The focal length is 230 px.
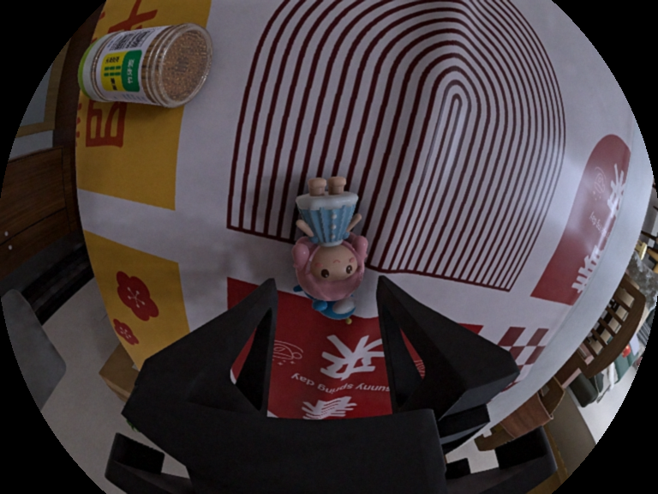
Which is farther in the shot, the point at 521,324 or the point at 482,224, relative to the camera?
the point at 521,324

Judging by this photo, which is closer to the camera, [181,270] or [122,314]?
[181,270]

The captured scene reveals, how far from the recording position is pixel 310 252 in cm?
10.5

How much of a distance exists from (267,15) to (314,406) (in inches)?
11.97

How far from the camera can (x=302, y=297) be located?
144mm

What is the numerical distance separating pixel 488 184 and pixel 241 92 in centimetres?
14.7

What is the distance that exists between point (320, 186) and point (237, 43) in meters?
0.09

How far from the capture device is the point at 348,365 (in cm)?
16.3

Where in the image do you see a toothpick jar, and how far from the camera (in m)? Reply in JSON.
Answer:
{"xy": [185, 52], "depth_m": 0.059}

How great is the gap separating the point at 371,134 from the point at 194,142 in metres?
0.10

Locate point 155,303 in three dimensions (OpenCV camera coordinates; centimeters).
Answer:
(-14.7, 4.8, 15.2)

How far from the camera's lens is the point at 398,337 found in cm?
9.5

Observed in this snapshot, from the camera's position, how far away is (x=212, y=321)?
0.214ft

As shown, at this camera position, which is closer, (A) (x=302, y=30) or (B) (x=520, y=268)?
(A) (x=302, y=30)

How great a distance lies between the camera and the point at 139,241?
12.7cm

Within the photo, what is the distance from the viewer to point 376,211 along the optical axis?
0.371 ft

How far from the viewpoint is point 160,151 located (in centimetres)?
10.2

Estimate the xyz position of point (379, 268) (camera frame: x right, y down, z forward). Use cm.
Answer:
(2.8, 1.2, 12.4)
